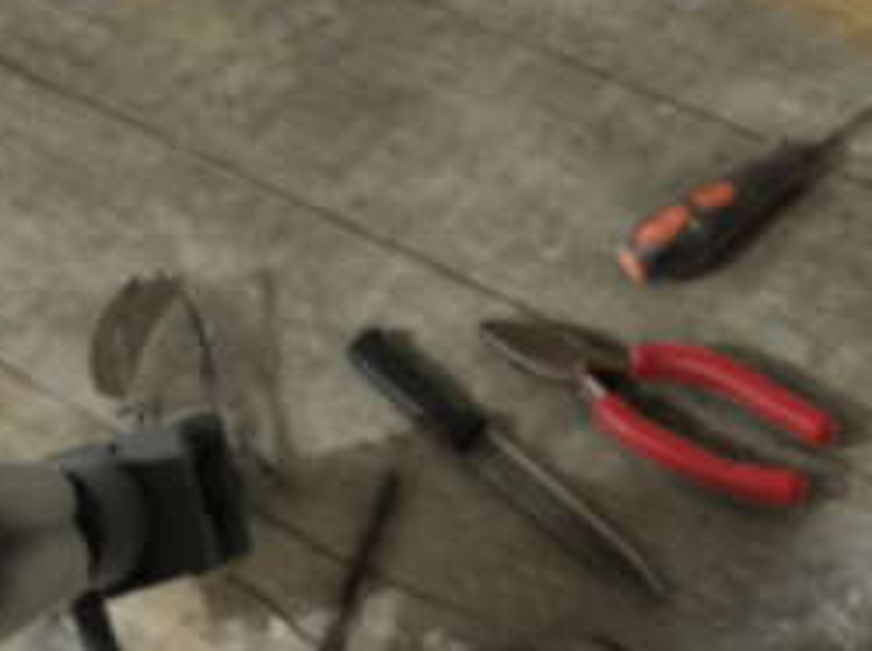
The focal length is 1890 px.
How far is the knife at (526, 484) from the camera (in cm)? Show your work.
Actual size ≈ 20.8 cm
Edges: (354, 340), (661, 597)
Size in the image = sqrt((661 - 354)^2 + (597 - 340)^2) = 400 px
Distance from the camera = focal length * actual size / size in the image = 1890 * 20.8 / 400 = 98.3 cm
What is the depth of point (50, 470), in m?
0.785
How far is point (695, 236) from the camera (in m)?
0.953
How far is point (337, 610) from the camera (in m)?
0.919
